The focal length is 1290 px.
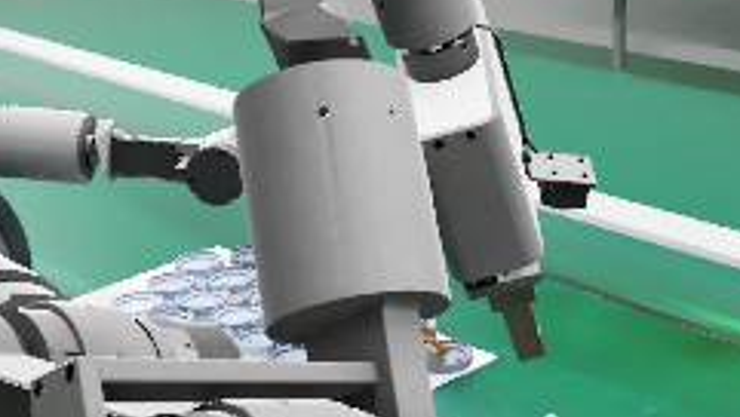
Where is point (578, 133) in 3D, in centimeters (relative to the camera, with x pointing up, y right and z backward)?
(12.9, 35.6, -217.8)

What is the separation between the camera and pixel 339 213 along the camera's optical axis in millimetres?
466

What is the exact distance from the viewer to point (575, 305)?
5.045 feet

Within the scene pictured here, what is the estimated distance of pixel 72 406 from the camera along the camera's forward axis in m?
0.39

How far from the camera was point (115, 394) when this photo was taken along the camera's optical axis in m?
0.41

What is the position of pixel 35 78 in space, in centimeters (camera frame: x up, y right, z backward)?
(27.5, -70.5, -281.3)

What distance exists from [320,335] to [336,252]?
44mm

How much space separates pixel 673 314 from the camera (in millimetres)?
1521

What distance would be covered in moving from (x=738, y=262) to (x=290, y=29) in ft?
4.10

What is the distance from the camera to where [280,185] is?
476 mm

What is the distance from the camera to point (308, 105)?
0.48 m

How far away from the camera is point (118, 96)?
263.1 cm

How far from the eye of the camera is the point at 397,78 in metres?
0.50

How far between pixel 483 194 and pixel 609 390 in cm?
79.6

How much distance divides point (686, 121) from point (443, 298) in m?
1.81

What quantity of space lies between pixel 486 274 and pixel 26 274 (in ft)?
0.85

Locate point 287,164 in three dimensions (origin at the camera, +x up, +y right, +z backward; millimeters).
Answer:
(16, -30, -477)

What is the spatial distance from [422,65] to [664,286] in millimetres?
1058
